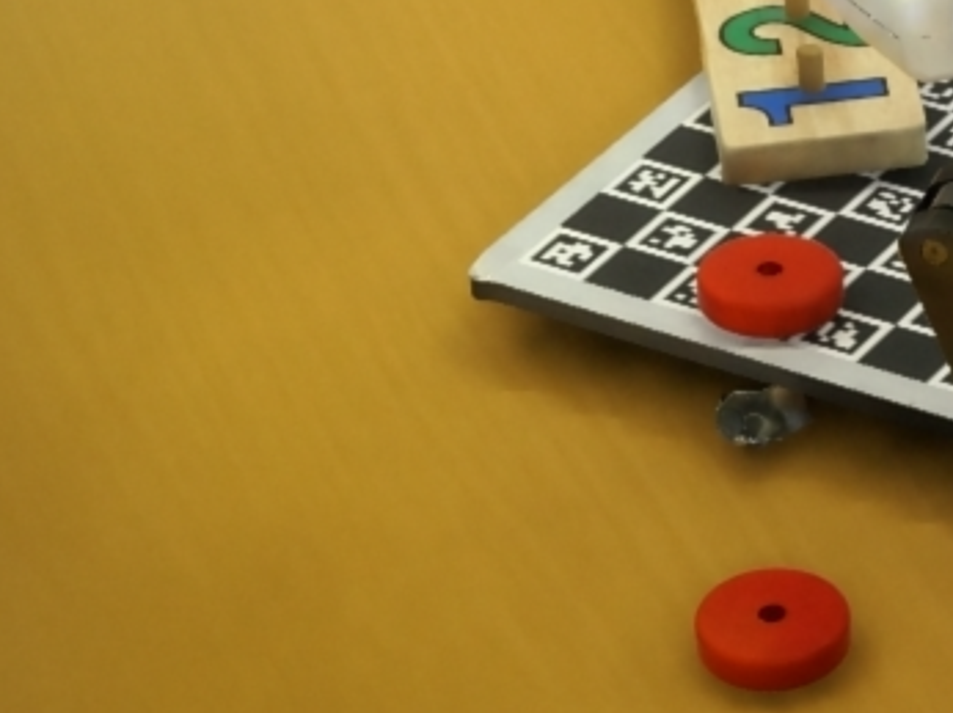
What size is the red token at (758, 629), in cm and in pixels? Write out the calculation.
Physical size ≈ 3.7 cm
Opposite edges: (694, 629), (851, 629)
Apparent size = 851 - 694 = 157 px
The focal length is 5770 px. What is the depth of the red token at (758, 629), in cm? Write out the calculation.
Distance = focal length * physical size / apparent size = 5770 * 3.7 / 157 = 136.0 cm
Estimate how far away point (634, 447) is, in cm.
143.9
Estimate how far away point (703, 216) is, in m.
1.49
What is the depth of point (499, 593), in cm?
139.4
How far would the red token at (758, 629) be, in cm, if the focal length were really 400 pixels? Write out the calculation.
Distance = focal length * physical size / apparent size = 400 * 3.7 / 157 = 9.4 cm
